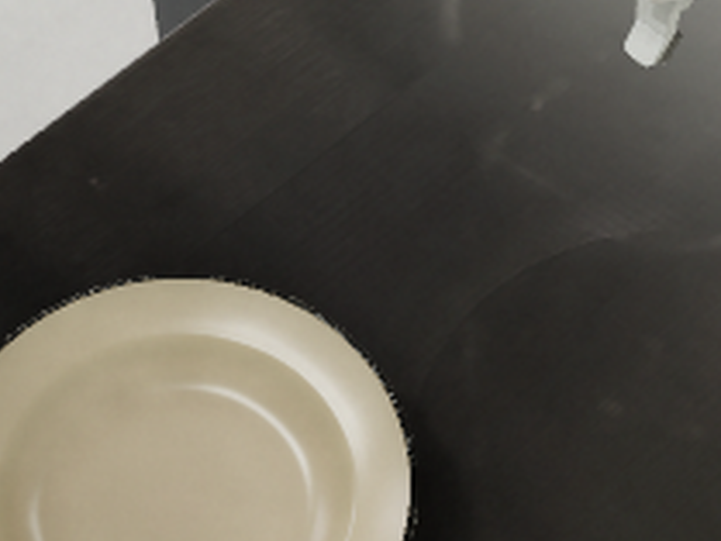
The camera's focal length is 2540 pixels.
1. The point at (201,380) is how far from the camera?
1.23 m
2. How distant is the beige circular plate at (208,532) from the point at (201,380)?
0.08 m
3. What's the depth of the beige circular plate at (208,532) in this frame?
1.20 m
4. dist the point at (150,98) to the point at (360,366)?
0.23 m
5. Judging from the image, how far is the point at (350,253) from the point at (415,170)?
0.06 m
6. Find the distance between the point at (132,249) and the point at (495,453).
0.22 m
